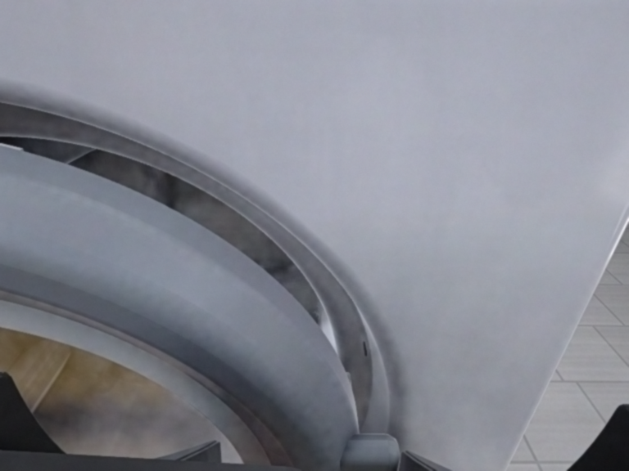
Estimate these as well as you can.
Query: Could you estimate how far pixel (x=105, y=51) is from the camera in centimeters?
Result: 8.4
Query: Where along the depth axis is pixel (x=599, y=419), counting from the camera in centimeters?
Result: 137.0
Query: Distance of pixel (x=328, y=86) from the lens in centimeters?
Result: 8.8
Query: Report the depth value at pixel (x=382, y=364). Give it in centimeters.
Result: 14.4
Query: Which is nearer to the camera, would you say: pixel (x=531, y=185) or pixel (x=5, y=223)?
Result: pixel (x=5, y=223)
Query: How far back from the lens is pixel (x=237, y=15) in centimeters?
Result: 8.1
